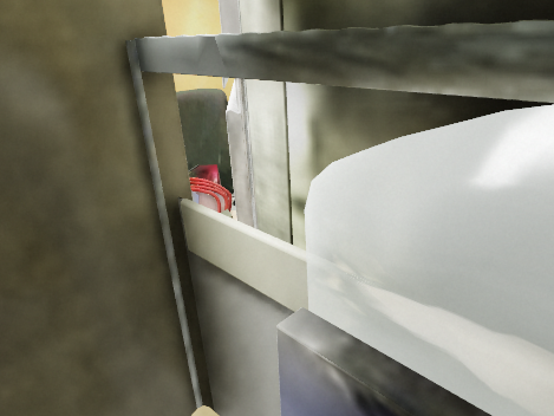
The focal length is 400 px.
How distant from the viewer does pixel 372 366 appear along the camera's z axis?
110mm

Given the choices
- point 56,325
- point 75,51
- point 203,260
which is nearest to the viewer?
point 75,51

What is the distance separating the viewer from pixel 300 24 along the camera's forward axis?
0.135 meters

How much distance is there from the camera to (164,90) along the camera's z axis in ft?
0.629

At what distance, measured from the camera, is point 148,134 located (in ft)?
0.613

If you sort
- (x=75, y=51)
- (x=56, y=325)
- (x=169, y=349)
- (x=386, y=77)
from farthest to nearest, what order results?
(x=169, y=349) > (x=56, y=325) > (x=75, y=51) > (x=386, y=77)

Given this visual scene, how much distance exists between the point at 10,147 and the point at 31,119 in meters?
0.013

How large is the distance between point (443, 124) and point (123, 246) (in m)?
0.154

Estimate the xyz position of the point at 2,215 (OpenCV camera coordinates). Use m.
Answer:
(-0.108, 0.003, 0.156)

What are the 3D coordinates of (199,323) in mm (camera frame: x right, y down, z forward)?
(-48, 71, 249)

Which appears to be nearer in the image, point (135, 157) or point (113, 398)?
point (135, 157)

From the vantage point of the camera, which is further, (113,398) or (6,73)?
(113,398)

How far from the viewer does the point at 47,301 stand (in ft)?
0.584

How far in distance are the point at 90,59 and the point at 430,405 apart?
0.560 feet

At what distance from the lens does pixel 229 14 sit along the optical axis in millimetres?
356

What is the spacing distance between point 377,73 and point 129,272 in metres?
0.159

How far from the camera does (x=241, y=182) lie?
0.424 meters

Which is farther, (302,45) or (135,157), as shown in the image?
(135,157)

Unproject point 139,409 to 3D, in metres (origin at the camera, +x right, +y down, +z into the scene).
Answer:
(-0.080, 0.117, 0.233)

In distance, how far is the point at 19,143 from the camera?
154 millimetres

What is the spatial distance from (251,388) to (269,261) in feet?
0.328

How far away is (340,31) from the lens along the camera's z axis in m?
0.101

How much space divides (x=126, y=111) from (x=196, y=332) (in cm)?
14.0
